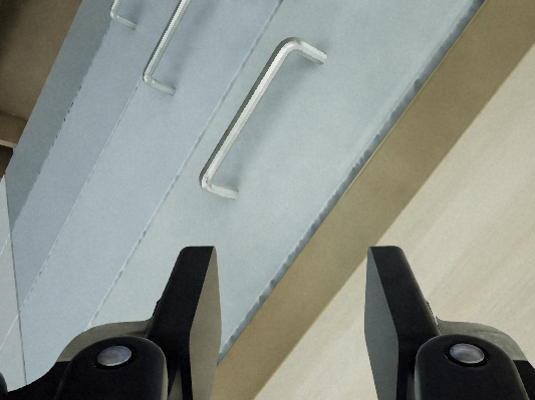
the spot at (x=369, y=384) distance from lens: 0.331 metres
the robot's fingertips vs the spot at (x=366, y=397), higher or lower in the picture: Higher
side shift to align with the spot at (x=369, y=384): 0.047 metres to the right
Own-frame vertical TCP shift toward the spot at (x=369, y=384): Down
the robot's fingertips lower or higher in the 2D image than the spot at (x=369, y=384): Higher
